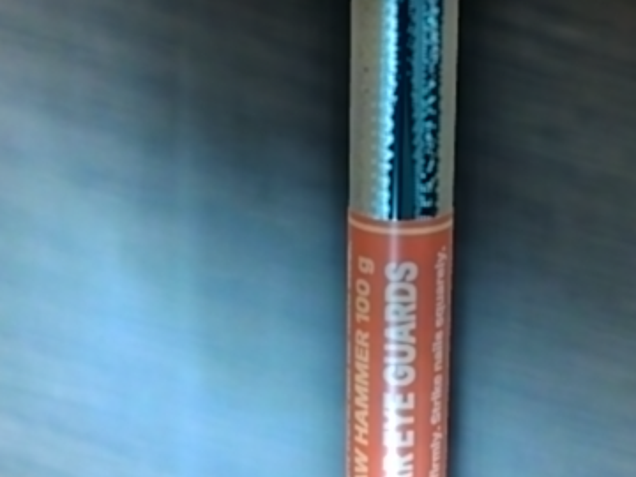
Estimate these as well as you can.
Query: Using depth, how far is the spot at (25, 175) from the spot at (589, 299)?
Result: Just about 5.7 centimetres.
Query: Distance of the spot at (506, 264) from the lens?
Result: 14.3 centimetres from the camera.
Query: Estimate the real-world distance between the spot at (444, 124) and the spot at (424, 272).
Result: approx 1.4 centimetres
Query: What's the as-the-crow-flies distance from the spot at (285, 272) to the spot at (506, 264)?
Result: They're about 2.2 centimetres apart.
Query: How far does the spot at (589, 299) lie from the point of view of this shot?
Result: Maybe 14.3 centimetres.
